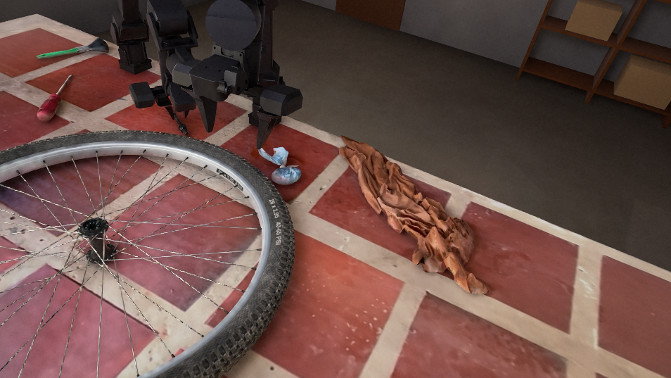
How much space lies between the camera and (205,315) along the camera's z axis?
0.658 metres

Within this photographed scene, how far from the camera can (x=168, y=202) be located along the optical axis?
0.834m

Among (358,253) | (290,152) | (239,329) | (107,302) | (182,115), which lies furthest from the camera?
(182,115)

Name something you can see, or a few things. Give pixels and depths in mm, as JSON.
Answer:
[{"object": "bicycle wheel", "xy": [278, 227], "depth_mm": 744}, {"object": "orange brown rag", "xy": [402, 211], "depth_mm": 845}, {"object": "red handled screwdriver", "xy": [53, 101], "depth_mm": 1016}, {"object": "green handled brush", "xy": [105, 48], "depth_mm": 1263}]

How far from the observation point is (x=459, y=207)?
0.923 metres

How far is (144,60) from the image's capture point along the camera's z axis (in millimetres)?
1211

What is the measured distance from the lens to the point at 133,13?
1.073 metres

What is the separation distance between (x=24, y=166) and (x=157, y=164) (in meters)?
0.234

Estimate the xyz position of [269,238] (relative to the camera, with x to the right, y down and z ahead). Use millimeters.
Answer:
(-116, 86, 732)

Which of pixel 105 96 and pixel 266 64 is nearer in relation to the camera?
pixel 266 64

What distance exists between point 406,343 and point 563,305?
0.319m

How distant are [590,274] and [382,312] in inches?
17.54

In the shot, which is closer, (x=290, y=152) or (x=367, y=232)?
(x=367, y=232)

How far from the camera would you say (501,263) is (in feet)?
2.656

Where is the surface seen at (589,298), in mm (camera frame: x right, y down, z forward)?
(475, 204, 769)

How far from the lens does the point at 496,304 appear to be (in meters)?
0.734

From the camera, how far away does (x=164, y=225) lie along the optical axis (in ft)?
2.584

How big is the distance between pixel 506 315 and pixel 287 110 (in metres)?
0.511
